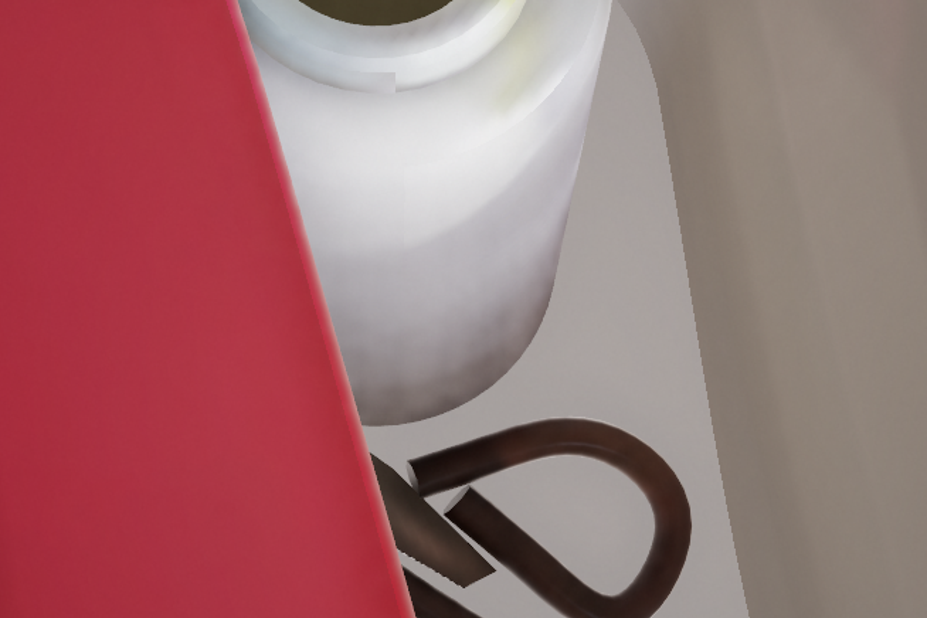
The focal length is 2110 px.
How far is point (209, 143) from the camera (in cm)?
11.0
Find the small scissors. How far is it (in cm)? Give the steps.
Location: (474, 462)
Edge pixels: (406, 460), (687, 557)
Size in pixels = sqrt((687 - 406)**2 + (557 - 460)**2) = 297 px
Real size ~ 3.7 cm
Distance = focal length * real size / size in pixels = 2110 * 3.7 / 297 = 26.3 cm
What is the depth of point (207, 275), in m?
0.108
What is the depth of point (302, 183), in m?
0.168
